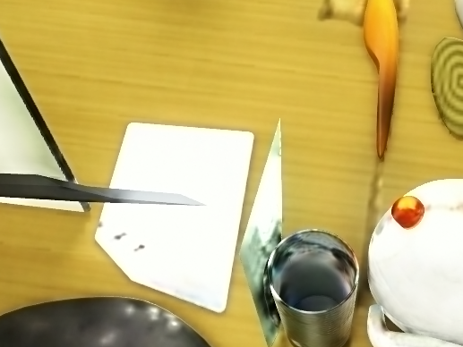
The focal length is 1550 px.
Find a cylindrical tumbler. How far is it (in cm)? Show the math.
Position in the image: (296, 281)
Edge pixels: (275, 305), (358, 278)
Size in pixels = sqrt((358 - 275)^2 + (305 - 278)^2) = 87 px
True size ≈ 8.1 cm
Distance from the camera = focal length * true size / size in pixels = 1550 * 8.1 / 87 = 144.3 cm
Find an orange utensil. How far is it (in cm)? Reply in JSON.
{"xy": [380, 46], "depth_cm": 167.8}
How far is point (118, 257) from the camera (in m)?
1.58
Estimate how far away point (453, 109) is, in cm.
163.7
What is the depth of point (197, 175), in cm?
162.3
